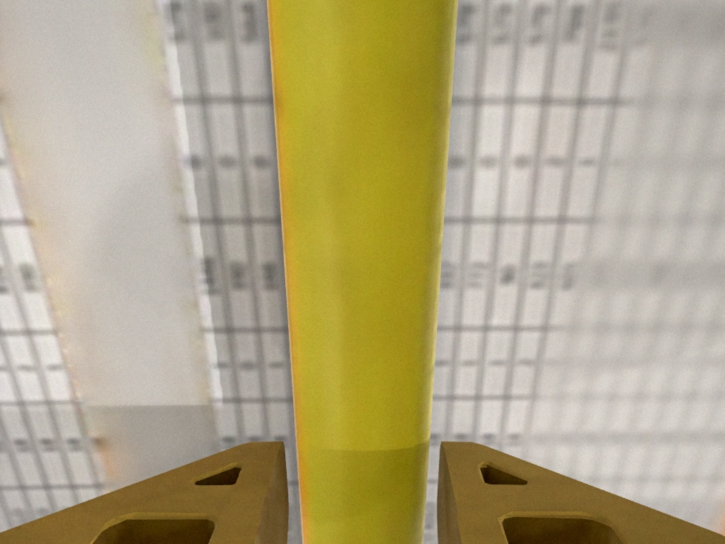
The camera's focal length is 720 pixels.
Quick check: how far is the yellow tube @ (347, 214) from the spot at pixel (340, 424)? Measure in centimeters. Roughly is fine. Tell me briefly.
Answer:
About 3 cm apart.
Quick check: how far is the spot at pixel (489, 98) from the spot at pixel (337, 486)? Measure in centimeters. Roughly is fine. Tell me briefly.
Answer:
About 5 cm apart.
Quick check: how far is the spot at pixel (106, 163) from the spot at pixel (573, 207)? Measure in centimeters. Roughly is fine. Tell me briefly.
Answer:
About 6 cm apart.
